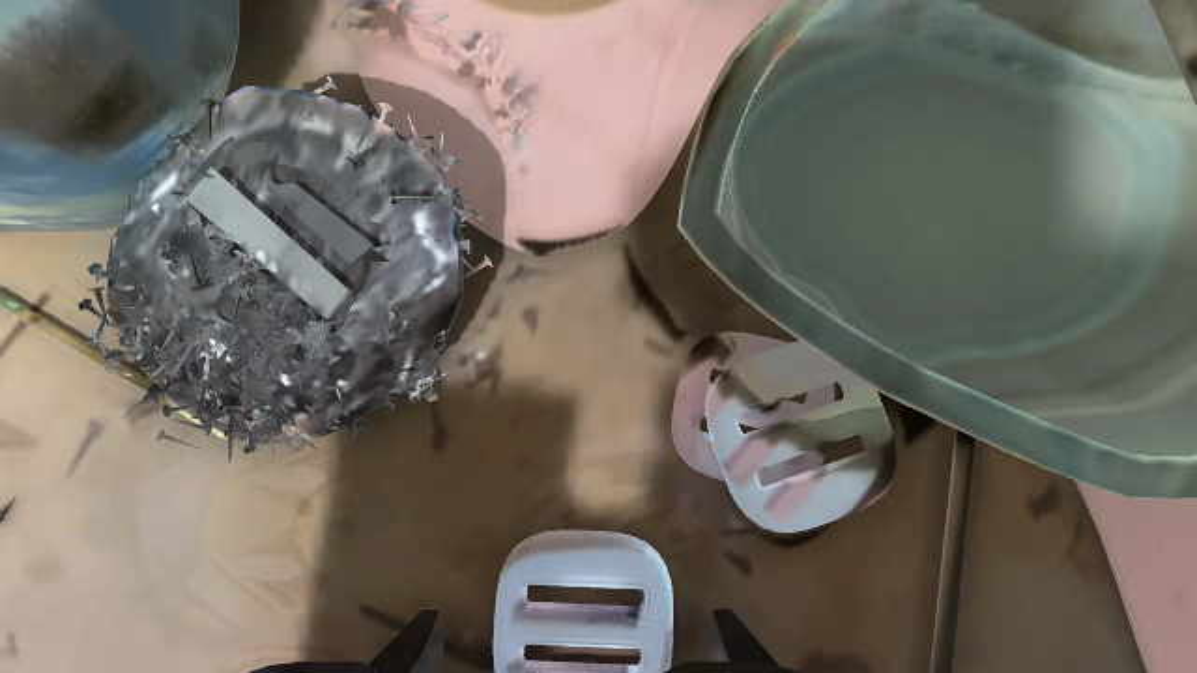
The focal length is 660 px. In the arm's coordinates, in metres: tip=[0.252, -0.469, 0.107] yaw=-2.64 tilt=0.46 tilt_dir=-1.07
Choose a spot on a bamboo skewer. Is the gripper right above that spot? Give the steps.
Bamboo skewer: at (34, 322)
Spot straight below the gripper: (579, 601)
Error right in the image ≈ -0.141 m
Error up in the image ≈ 0.069 m
Image right, in the arm's axes = (cos(yaw), sin(yaw)) = (cos(-2.64), sin(-2.64)) = (-0.877, -0.481)
Image up, in the arm's axes = (-sin(yaw), cos(yaw)) = (0.481, -0.877)
Move = error right × image right + error up × image up = -0.141 × (-0.877, -0.481) + 0.069 × (0.481, -0.877) = (0.157, 0.007) m
Target = tip + move = (0.252, -0.469) + (0.157, 0.007) = (0.409, -0.462) m
Distance to move = √(0.157² + 0.007²) = 0.157 m
Lined up (within 0.02 m)? 0.157 ≥ 0.02, so no
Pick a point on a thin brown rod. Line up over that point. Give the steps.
Thin brown rod: at (958, 518)
Spot straight below the gripper: (579, 601)
Error right in the image ≈ 0.094 m
Error up in the image ≈ 0.021 m
Image right, in the arm's axes = (cos(yaw), sin(yaw)) = (cos(-2.64), sin(-2.64)) = (-0.877, -0.481)
Image up, in the arm's axes = (-sin(yaw), cos(yaw)) = (0.481, -0.877)
Move = error right × image right + error up × image up = 0.094 × (-0.877, -0.481) + 0.021 × (0.481, -0.877) = (-0.072, -0.064) m
Target = tip + move = (0.252, -0.469) + (-0.072, -0.064) = (0.180, -0.533) m
Distance to move = √((-0.072)² + (-0.064)²) = 0.096 m
Lined up before the move (within 0.02 m)? 0.096 ≥ 0.02, so no
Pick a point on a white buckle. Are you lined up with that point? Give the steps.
White buckle: at (775, 511)
Spot straight below the gripper: (579, 601)
Error right in the image ≈ 0.048 m
Error up in the image ≈ 0.023 m
Image right, in the arm's axes = (cos(yaw), sin(yaw)) = (cos(-2.64), sin(-2.64)) = (-0.877, -0.481)
Image up, in the arm's axes = (-sin(yaw), cos(yaw)) = (0.481, -0.877)
Move = error right × image right + error up × image up = 0.048 × (-0.877, -0.481) + 0.023 × (0.481, -0.877) = (-0.031, -0.043) m
Target = tip + move = (0.252, -0.469) + (-0.031, -0.043) = (0.221, -0.512) m
Distance to move = √((-0.031)² + (-0.043)²) = 0.053 m
Lined up (within 0.02 m)? 0.053 ≥ 0.02, so no
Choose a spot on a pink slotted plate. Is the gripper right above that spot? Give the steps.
Pink slotted plate: at (702, 359)
Spot straight below the gripper: (579, 601)
Error right in the image ≈ 0.031 m
Error up in the image ≈ 0.061 m
Image right, in the arm's axes = (cos(yaw), sin(yaw)) = (cos(-2.64), sin(-2.64)) = (-0.877, -0.481)
Image up, in the arm's axes = (-sin(yaw), cos(yaw)) = (0.481, -0.877)
Move = error right × image right + error up × image up = 0.031 × (-0.877, -0.481) + 0.061 × (0.481, -0.877) = (0.002, -0.068) m
Target = tip + move = (0.252, -0.469) + (0.002, -0.068) = (0.254, -0.537) m
Distance to move = √(0.002² + (-0.068)²) = 0.068 m
Lined up (within 0.02 m)? 0.068 ≥ 0.02, so no
